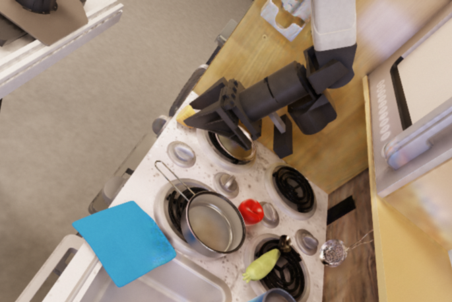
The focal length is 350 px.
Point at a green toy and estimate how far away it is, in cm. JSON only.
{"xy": [269, 257], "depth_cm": 53.9}
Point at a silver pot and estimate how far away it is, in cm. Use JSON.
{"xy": [208, 225], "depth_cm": 51.9}
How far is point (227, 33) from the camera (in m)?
0.730
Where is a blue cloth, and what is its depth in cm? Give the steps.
Location: (121, 230)
Endpoints: (104, 210), (147, 272)
Apparent size = sqrt((147 - 104)**2 + (272 - 210)**2) = 75 px
Real size ~ 9.8 cm
Distance from the camera = focal length * real size / apparent size = 350 * 9.8 / 75 = 45.7 cm
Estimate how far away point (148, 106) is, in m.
1.521
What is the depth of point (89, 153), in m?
1.220
